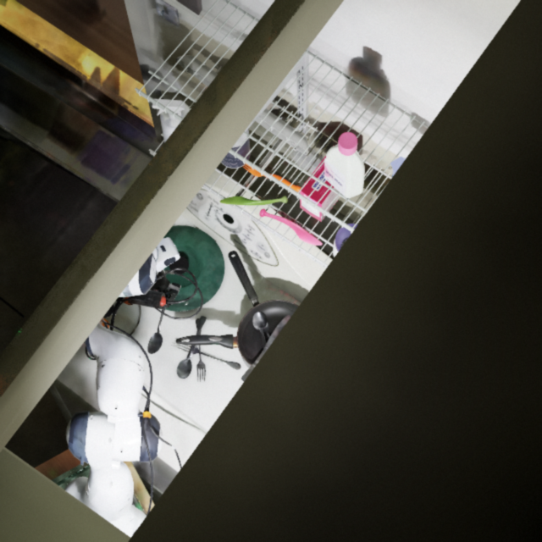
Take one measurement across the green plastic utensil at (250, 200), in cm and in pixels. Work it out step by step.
Actual size ≈ 17.3 cm
Endpoints: (220, 201), (287, 200)
Apparent size = √((287 - 220)² + (201 - 200)²) = 67 px
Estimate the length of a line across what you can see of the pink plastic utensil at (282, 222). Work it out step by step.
Actual size ≈ 17.8 cm
Endpoints: (260, 210), (321, 245)
Apparent size = √((321 - 260)² + (245 - 210)²) = 70 px
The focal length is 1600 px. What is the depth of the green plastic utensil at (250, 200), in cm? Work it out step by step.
Depth = focal length × actual size / apparent size = 1600 × 17.3 / 67 = 413.1 cm
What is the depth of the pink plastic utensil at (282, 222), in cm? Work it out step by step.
Depth = focal length × actual size / apparent size = 1600 × 17.8 / 70 = 406.9 cm
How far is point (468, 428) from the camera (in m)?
2.315
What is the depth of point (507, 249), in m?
2.397
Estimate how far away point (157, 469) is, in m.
4.521
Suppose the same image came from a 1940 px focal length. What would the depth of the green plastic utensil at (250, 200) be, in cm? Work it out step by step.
Depth = focal length × actual size / apparent size = 1940 × 17.3 / 67 = 500.9 cm
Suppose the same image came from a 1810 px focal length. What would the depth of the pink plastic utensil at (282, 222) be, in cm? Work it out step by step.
Depth = focal length × actual size / apparent size = 1810 × 17.8 / 70 = 460.3 cm
